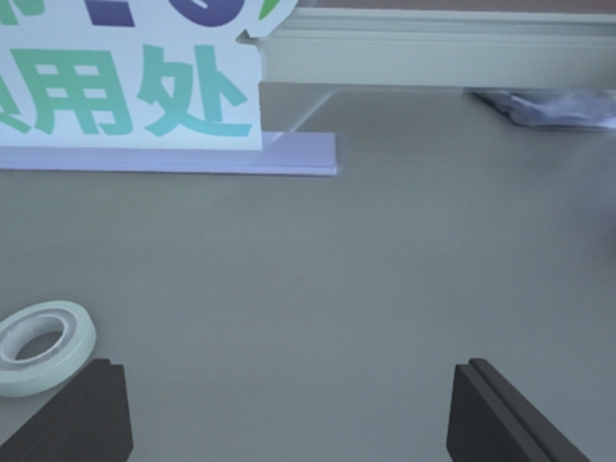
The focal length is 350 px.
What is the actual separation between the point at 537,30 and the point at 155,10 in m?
0.317

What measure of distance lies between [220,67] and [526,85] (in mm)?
281

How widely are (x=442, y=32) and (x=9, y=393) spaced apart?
0.379 m

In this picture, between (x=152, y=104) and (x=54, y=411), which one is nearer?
(x=54, y=411)

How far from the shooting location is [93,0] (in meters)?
0.270

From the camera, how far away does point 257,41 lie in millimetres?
302

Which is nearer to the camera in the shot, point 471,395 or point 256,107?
point 471,395

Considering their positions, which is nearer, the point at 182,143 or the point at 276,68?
the point at 276,68

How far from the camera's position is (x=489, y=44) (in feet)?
1.023

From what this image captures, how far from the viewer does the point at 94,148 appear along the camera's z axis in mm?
358

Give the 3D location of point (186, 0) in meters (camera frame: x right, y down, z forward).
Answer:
(-0.096, -0.182, 0.272)

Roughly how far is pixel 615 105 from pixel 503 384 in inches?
25.19

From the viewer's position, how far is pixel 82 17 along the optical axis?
27.7cm

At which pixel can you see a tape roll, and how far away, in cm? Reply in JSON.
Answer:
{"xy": [1, 368], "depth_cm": 15.8}

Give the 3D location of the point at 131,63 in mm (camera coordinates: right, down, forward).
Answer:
(-156, -148, 302)

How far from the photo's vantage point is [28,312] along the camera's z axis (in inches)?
7.12

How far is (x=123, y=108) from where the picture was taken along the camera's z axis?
1.082 ft

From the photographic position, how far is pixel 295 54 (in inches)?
12.20
